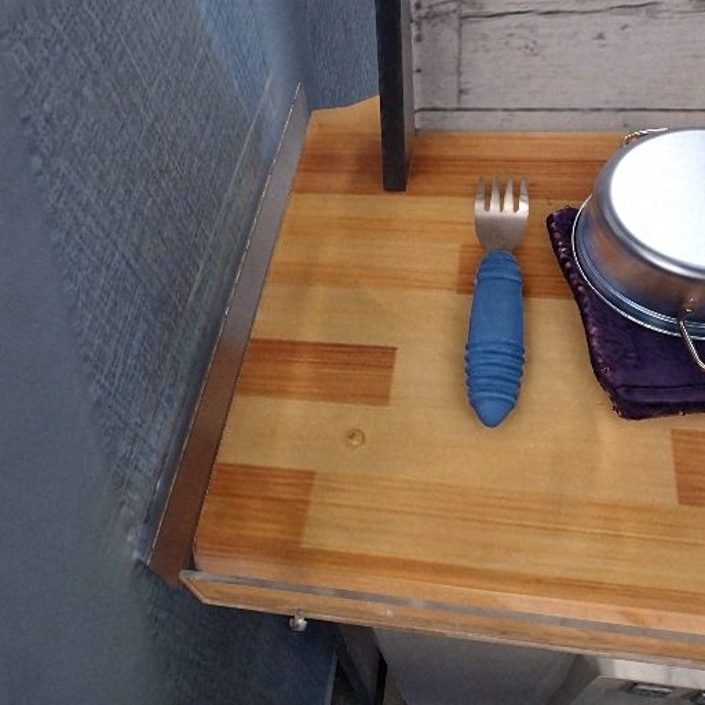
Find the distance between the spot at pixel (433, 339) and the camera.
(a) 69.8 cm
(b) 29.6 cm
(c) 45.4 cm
(b) 29.6 cm
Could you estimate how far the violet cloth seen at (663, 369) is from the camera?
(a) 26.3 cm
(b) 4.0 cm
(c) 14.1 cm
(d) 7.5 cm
(a) 26.3 cm
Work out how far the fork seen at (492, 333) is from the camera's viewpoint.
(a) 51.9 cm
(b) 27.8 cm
(b) 27.8 cm
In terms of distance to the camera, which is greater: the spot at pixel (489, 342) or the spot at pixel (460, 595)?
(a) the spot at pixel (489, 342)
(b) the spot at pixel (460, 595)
(a) the spot at pixel (489, 342)
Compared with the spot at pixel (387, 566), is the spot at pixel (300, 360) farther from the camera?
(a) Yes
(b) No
(a) Yes
